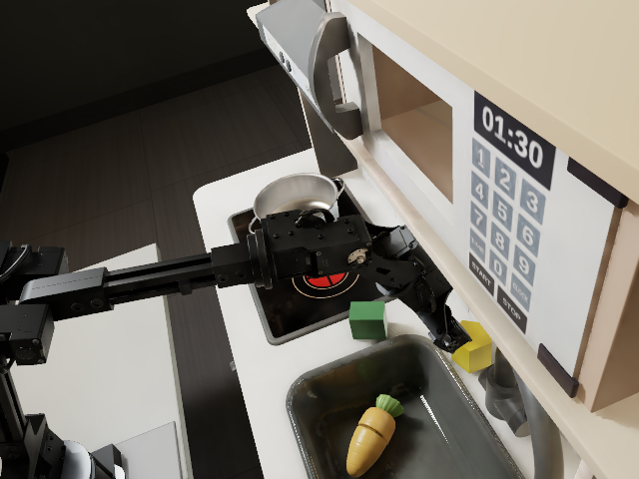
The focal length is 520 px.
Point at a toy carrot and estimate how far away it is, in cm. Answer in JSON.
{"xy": [365, 437], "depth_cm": 54.1}
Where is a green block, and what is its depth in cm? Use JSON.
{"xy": [361, 312], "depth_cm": 58.5}
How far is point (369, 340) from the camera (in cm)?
60.0
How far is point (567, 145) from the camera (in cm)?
15.9
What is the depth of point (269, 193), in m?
0.773
